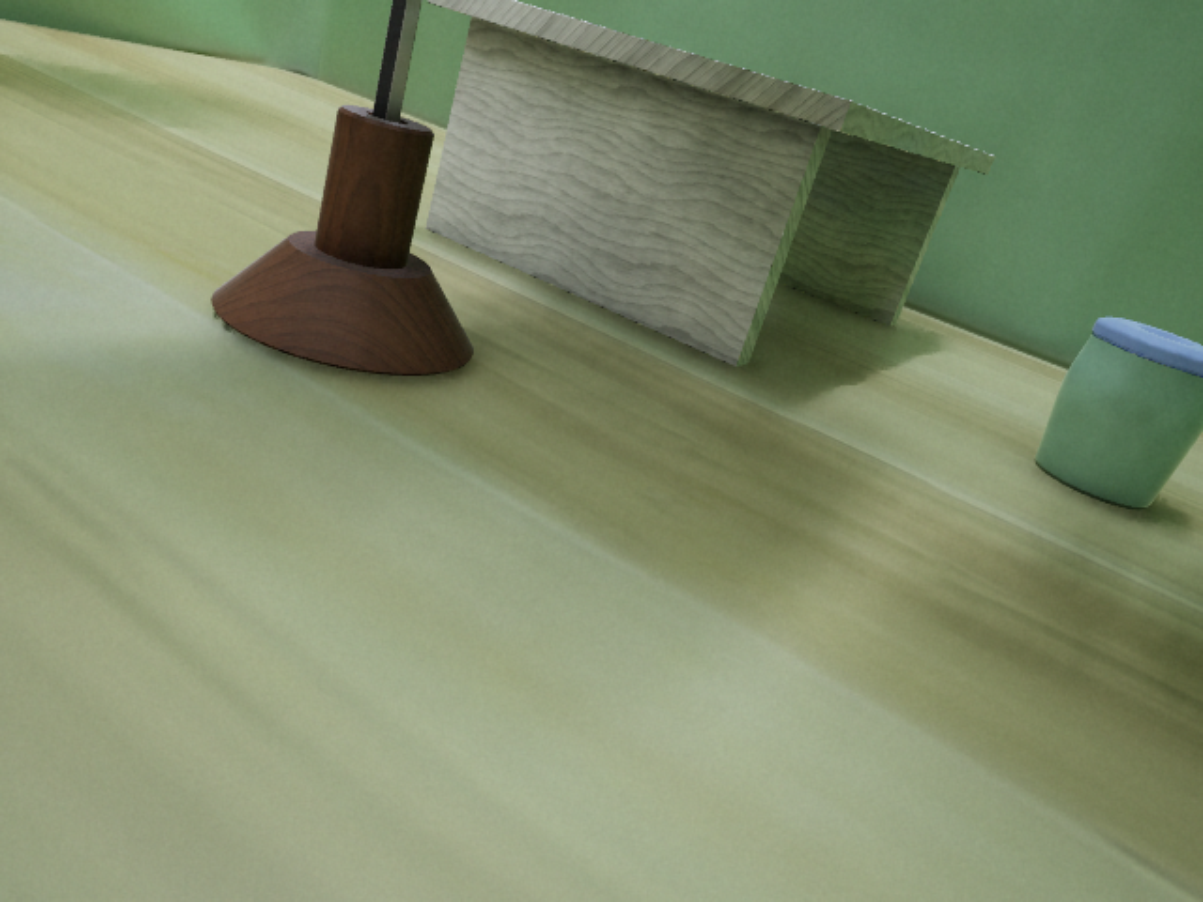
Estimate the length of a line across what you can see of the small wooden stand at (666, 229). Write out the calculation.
Physical span: about 10.0 cm
Edges: (639, 322), (717, 60)
Apparent span = sqrt((717 - 639)^2 + (322 - 60)^2) = 273 px
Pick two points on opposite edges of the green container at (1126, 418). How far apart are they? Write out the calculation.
Physical span: about 5.0 cm
Edges: (1095, 497), (1150, 360)
Apparent span = sqrt((1150 - 1095)^2 + (497 - 360)^2) = 148 px
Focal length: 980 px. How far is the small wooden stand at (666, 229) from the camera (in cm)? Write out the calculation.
Depth = focal length * physical span / apparent span = 980 * 10.0 / 273 = 35.9 cm
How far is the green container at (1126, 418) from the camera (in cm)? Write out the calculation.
Depth = focal length * physical span / apparent span = 980 * 5.0 / 148 = 33.1 cm
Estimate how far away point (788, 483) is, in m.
0.272
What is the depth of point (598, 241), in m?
0.390
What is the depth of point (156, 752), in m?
0.122
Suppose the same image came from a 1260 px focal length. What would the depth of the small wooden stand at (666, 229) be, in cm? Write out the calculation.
Depth = focal length * physical span / apparent span = 1260 * 10.0 / 273 = 46.2 cm
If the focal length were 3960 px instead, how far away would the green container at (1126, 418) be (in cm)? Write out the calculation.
Depth = focal length * physical span / apparent span = 3960 * 5.0 / 148 = 133.8 cm
